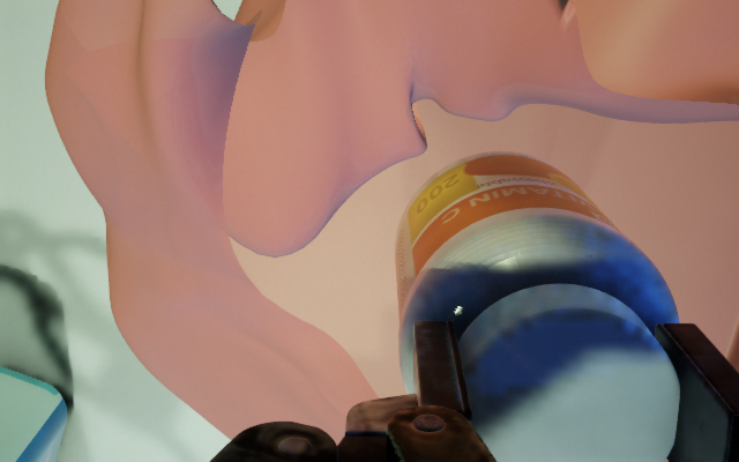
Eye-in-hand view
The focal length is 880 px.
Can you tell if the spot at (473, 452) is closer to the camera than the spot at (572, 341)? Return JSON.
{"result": true}
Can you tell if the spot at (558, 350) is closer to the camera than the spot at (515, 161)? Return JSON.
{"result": true}
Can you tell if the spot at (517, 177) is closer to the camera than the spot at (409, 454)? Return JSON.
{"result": false}
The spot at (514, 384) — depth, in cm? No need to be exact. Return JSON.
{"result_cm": 15}
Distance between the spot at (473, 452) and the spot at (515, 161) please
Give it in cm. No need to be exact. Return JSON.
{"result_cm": 12}
